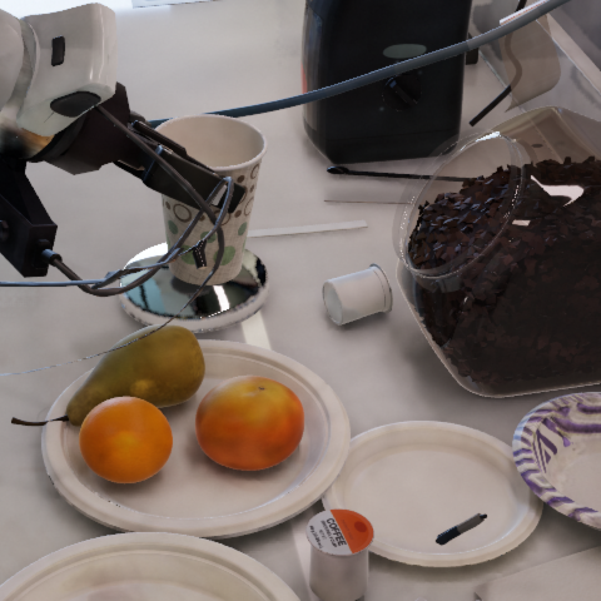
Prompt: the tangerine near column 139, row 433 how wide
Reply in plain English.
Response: A grasp on the tangerine near column 139, row 433 requires a jaw opening of about 0.065 meters.

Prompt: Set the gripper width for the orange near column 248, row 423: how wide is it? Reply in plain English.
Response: The orange near column 248, row 423 is roughly 0.077 meters across.

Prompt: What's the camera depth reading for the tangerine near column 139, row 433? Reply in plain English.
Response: The tangerine near column 139, row 433 appears at a camera distance of 0.958 meters.

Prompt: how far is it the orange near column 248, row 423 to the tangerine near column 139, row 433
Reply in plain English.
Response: Going straight from the orange near column 248, row 423 to the tangerine near column 139, row 433 covers 0.076 meters.

